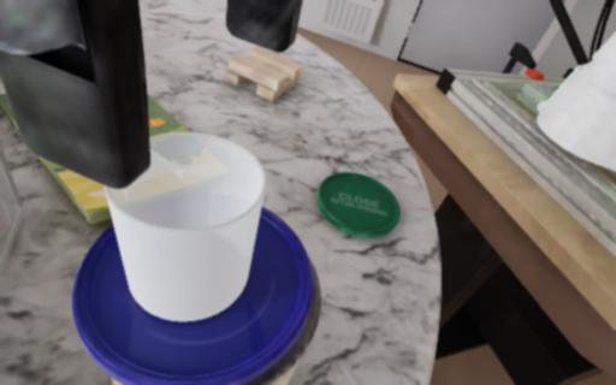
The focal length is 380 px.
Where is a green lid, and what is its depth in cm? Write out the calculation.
Pixel: (347, 191)
Endpoints: (320, 185), (398, 224)
Apparent size = sqrt((398 - 320)**2 + (224 - 185)**2) = 87 px
Real size ~ 8.6 cm
Distance = focal length * real size / apparent size = 380 * 8.6 / 87 = 37.6 cm
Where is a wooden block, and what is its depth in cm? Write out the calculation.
Pixel: (241, 67)
Endpoints: (229, 59), (284, 85)
Apparent size = sqrt((284 - 229)**2 + (85 - 59)**2) = 61 px
Real size ~ 7.9 cm
Distance = focal length * real size / apparent size = 380 * 7.9 / 61 = 49.2 cm
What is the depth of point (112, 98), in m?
0.053
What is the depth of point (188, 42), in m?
0.569
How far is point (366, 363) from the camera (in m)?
0.267
